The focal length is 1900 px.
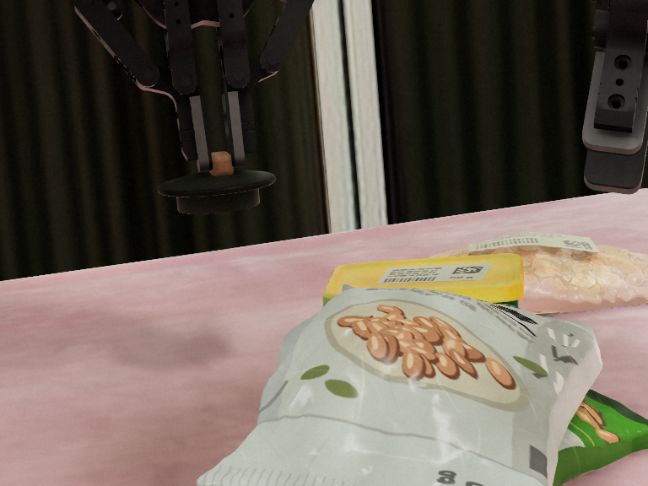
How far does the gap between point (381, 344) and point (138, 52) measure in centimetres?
32.0

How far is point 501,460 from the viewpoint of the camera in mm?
649

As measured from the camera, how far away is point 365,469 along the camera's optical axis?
2.109 ft

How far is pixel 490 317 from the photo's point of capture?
2.385ft

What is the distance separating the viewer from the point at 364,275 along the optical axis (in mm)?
897

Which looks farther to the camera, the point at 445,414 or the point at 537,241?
the point at 537,241

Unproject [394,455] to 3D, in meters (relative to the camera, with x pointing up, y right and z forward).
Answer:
(-0.072, 0.024, 0.648)

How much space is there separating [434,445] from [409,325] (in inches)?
2.19

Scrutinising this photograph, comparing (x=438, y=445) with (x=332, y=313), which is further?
(x=332, y=313)

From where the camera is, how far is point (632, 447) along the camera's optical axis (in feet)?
2.514

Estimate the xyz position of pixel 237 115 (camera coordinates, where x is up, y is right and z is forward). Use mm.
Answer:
(64, -43, 954)

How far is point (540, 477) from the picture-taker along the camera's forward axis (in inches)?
25.51

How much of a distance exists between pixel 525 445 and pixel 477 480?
0.030 meters

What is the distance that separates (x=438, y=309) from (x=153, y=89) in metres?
0.295

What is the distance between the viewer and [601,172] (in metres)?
0.731

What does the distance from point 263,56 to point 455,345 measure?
1.010 ft

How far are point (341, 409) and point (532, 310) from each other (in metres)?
0.367

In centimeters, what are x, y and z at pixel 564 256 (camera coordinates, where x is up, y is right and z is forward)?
(-0.7, 13.1, 103.4)

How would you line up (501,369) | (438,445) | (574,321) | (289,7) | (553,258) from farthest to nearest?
(553,258) > (289,7) > (574,321) > (501,369) > (438,445)

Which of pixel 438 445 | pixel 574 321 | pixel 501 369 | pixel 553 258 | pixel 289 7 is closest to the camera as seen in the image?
pixel 438 445

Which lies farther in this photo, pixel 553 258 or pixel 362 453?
pixel 553 258

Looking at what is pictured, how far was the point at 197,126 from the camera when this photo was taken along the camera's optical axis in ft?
3.122

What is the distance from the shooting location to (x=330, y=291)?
864 mm
